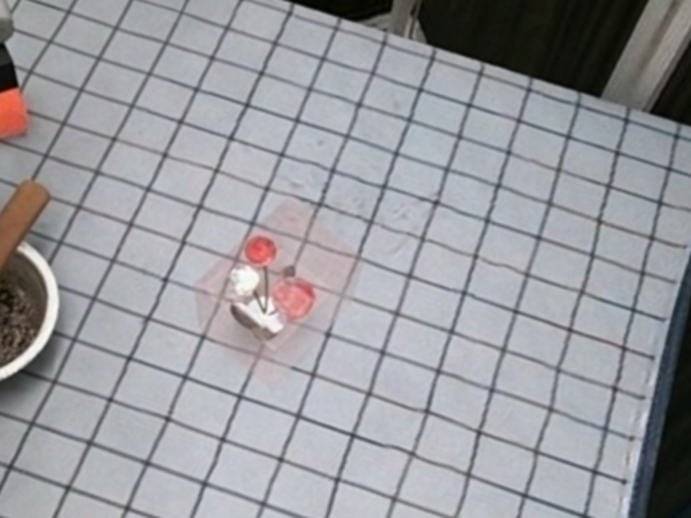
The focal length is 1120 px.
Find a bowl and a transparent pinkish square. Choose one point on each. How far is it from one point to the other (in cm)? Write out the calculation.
Bowl: pixel (43, 305), depth ≈ 90.1 cm
Transparent pinkish square: pixel (286, 266), depth ≈ 86.8 cm
Gap in the image plane ≈ 20.0 cm
Depth gap = 90.1 − 86.8 = 3.3 cm
Distance = √(gap in the image plane² + depth gap²) = √(20.0² + 3.3²) = 20.3 cm
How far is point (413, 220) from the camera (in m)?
0.993
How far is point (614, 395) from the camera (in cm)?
93.5
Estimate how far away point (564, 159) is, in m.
1.036
